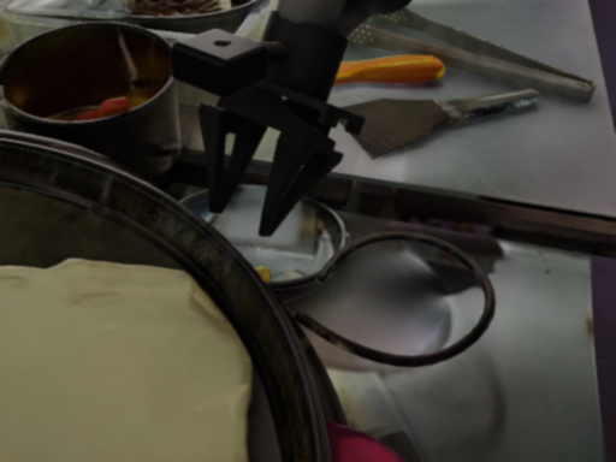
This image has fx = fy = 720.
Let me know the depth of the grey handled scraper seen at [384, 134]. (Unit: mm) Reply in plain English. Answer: That's 692 mm.
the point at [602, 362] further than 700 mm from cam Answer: yes
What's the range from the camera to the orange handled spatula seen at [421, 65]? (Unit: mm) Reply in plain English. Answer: Roughly 783 mm from the viewpoint.
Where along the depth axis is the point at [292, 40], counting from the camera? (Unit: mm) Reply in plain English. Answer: About 471 mm.
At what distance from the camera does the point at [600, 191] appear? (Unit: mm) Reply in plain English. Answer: Somewhere near 644 mm.
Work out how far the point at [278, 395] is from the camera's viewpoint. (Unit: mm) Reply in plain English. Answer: That's 396 mm.
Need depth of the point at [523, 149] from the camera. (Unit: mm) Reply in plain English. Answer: Looks like 695 mm.
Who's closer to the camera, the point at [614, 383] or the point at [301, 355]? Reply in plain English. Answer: The point at [301, 355] is nearer.
